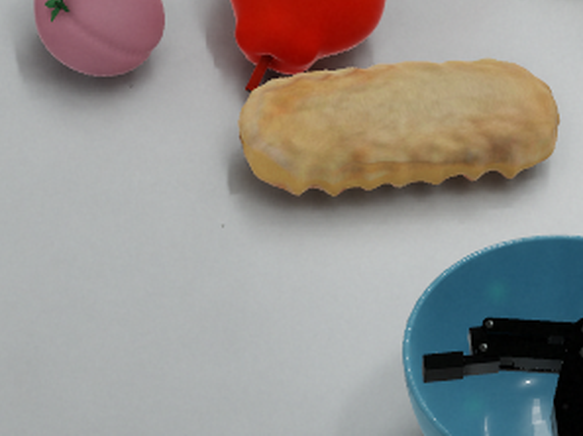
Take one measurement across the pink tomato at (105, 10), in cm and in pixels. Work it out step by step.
True size: about 6.4 cm
Endpoints: (33, 10), (164, 10)
Apparent size = 164 - 33 = 131 px
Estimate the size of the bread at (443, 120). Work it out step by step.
True size: about 15.2 cm
Endpoints: (241, 141), (557, 109)
Apparent size = sqrt((557 - 241)^2 + (141 - 109)^2) = 318 px
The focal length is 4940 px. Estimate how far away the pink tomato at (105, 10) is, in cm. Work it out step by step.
Distance = focal length * true size / apparent size = 4940 * 6.4 / 131 = 241.3 cm
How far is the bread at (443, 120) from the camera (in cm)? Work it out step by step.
Distance = focal length * true size / apparent size = 4940 * 15.2 / 318 = 236.1 cm
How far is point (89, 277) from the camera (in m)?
2.30
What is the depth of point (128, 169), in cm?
235.3
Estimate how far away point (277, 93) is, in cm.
235.2
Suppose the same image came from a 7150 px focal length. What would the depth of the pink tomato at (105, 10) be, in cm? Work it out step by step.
Distance = focal length * true size / apparent size = 7150 * 6.4 / 131 = 349.3 cm
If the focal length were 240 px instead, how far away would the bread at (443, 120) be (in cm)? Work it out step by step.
Distance = focal length * true size / apparent size = 240 * 15.2 / 318 = 11.5 cm
